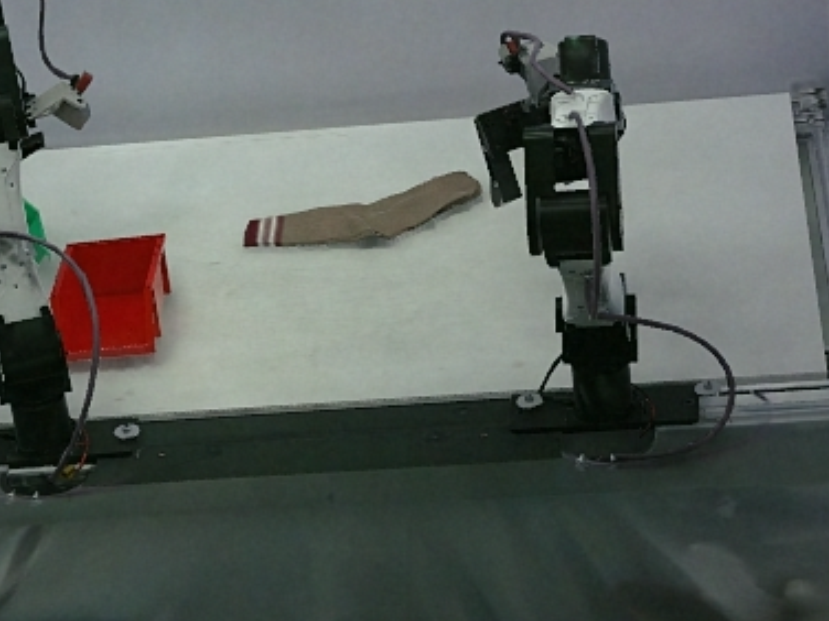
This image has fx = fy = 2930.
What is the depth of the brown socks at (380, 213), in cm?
364.9
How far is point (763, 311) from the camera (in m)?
3.282
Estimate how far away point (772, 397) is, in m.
3.130
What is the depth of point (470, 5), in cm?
380.5
